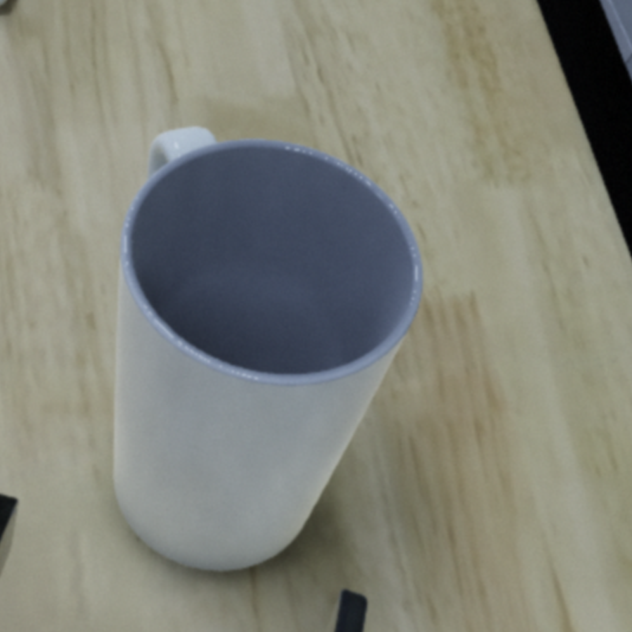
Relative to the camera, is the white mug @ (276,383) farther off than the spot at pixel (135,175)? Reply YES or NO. NO.
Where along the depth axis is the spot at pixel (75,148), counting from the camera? 59.4cm.
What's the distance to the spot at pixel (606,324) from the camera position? 59.1cm.
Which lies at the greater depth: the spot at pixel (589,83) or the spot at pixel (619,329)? The spot at pixel (589,83).
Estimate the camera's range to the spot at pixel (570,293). 59.7cm.
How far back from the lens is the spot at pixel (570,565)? 52.5cm.
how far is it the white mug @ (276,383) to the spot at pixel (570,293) 23.5cm.
